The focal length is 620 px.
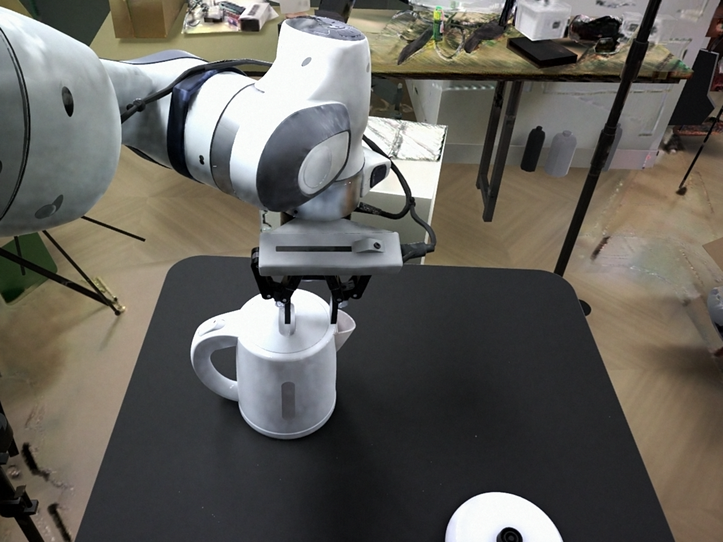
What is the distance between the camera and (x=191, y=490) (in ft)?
2.46

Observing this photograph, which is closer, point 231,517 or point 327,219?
point 327,219

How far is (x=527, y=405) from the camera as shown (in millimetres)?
879

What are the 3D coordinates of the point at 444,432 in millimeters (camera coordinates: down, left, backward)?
(218, -111, -835)

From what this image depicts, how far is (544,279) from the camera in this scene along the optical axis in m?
1.09

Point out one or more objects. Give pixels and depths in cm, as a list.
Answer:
- white electric kettle [276, 370]: 72.4 cm

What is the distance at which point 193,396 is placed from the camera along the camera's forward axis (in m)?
0.85

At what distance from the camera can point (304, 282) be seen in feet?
3.43

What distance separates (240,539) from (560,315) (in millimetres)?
610

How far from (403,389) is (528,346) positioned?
22.2 cm

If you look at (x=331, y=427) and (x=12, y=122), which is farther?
(x=331, y=427)

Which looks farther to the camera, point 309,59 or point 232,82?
point 309,59

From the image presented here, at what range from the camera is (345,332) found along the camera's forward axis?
2.489ft

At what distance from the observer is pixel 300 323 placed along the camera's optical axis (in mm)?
749

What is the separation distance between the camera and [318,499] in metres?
0.75

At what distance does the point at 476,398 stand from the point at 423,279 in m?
0.26

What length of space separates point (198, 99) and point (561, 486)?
24.93 inches

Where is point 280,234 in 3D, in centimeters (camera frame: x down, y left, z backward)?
(-3.4, 7.5, -57.7)
